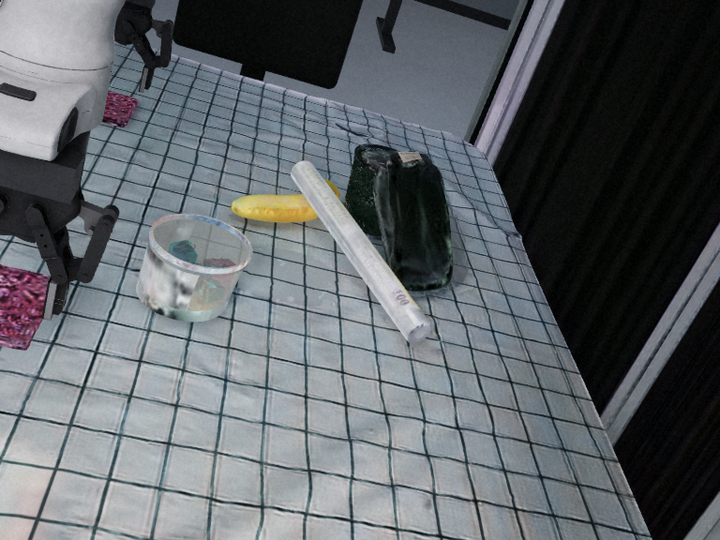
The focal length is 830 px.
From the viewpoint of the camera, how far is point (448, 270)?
102.4 cm

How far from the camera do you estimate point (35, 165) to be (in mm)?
513

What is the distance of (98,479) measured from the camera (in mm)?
616

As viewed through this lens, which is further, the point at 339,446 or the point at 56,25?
the point at 339,446

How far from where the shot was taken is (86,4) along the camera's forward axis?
0.507m

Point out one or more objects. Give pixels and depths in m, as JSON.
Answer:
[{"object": "yellow banana", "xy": [285, 212], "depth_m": 1.032}, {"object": "clear round tub", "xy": [196, 303], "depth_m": 0.800}]

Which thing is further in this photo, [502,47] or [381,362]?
[502,47]

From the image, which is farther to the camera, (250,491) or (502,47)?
(502,47)

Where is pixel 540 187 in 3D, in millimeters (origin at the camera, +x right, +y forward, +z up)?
(361, 1656, 166)

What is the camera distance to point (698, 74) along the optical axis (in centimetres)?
134.5

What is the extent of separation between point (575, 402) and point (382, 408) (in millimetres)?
243

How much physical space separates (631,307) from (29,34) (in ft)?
3.886

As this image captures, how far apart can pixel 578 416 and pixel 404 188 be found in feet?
1.110

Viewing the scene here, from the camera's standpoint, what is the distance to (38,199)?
0.596 m

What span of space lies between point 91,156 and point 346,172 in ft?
1.247

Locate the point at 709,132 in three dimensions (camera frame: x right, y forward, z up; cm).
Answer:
(56.1, 133.0, 22.1)

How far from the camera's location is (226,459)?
67.4cm

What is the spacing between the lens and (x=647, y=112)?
1.434 m
